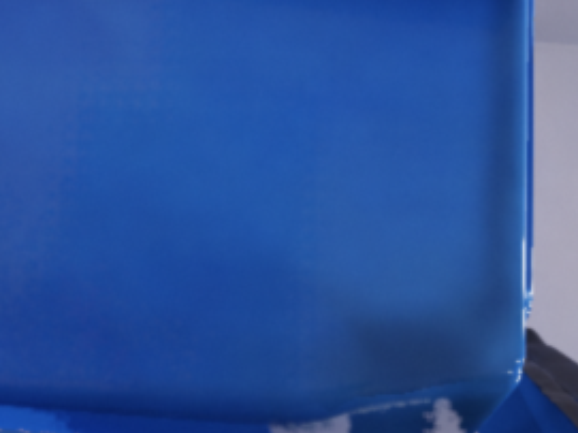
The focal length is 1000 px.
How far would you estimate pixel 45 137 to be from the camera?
9.3 cm

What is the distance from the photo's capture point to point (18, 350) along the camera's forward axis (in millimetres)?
85

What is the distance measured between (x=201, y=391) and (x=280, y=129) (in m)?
0.026

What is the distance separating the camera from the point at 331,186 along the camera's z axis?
9.1 centimetres

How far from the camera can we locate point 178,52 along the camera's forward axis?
0.318 ft

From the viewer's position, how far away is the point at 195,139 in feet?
0.306

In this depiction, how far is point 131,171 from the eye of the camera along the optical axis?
92 millimetres

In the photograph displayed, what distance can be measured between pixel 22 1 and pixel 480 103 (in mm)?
46

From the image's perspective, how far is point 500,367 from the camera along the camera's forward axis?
0.277 feet

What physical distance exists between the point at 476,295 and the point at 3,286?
4.1 cm

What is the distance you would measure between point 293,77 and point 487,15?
0.066 feet

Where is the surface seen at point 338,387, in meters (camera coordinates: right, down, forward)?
(0.004, 0.014, 0.084)

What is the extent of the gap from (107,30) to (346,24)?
0.076 ft

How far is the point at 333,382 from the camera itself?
0.084 metres

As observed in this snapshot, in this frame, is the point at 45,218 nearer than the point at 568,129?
Yes

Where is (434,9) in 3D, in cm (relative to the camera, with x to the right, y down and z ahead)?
(1.4, -2.0, 9.9)

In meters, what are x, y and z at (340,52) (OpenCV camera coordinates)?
(0.005, -0.016, 0.097)

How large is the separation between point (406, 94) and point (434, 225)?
0.044 ft

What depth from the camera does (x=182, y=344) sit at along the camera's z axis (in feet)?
0.279

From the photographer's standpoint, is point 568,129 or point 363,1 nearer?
point 363,1
